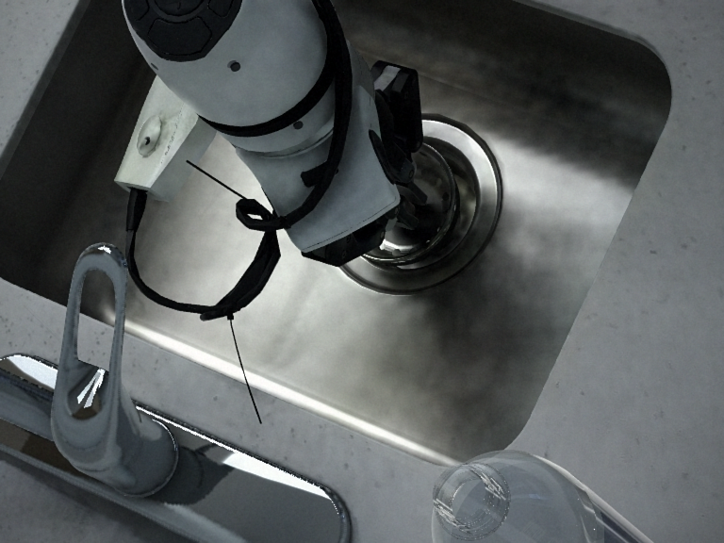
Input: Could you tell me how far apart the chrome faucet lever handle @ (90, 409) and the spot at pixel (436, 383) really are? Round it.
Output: roughly 0.3 m
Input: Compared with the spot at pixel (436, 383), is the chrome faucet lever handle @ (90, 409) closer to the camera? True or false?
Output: true
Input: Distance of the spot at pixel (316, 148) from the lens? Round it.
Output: roughly 1.4 m
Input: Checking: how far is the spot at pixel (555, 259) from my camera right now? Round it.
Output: roughly 1.6 m
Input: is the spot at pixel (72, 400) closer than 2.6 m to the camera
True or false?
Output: true
